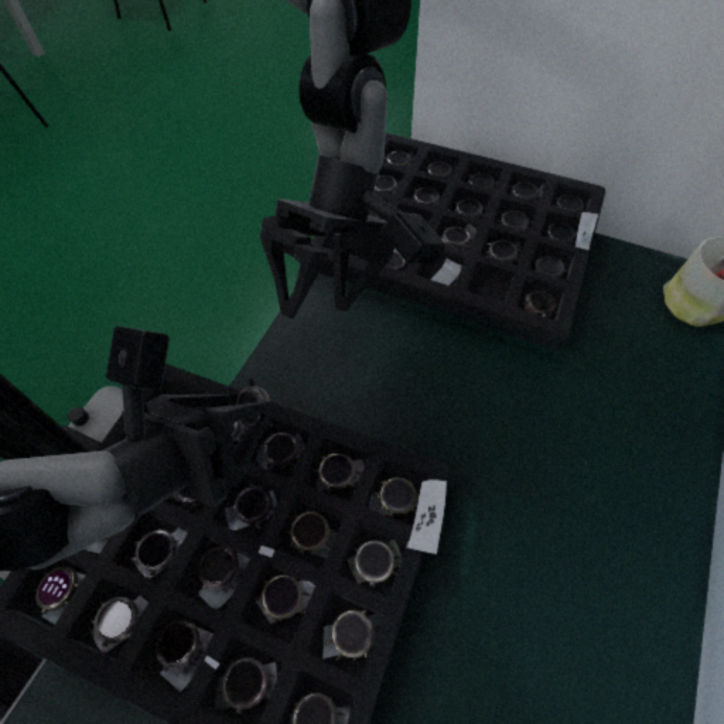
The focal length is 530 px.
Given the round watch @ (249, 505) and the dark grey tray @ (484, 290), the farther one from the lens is the dark grey tray.
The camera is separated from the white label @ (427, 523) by 53.0 cm.
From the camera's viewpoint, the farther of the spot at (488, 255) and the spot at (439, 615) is the spot at (488, 255).
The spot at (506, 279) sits 73.1 cm from the camera.
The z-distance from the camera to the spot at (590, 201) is 78.9 cm.
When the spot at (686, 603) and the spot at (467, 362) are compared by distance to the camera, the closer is the spot at (686, 603).
